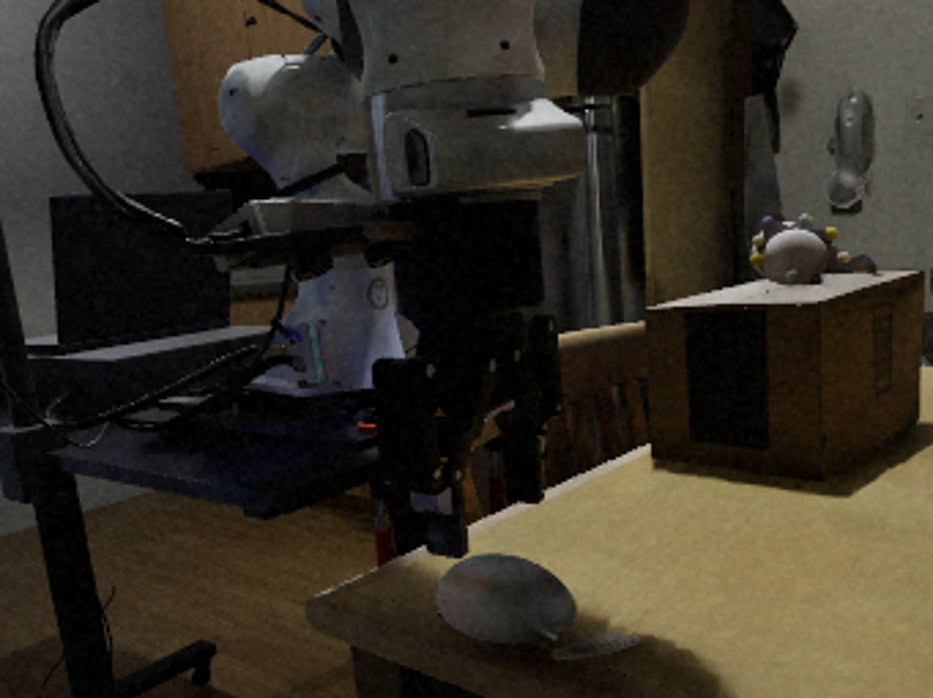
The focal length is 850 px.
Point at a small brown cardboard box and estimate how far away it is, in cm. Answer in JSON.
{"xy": [740, 398], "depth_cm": 70.4}
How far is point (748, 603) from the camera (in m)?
0.47
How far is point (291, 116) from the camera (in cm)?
94.5
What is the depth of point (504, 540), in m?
0.61
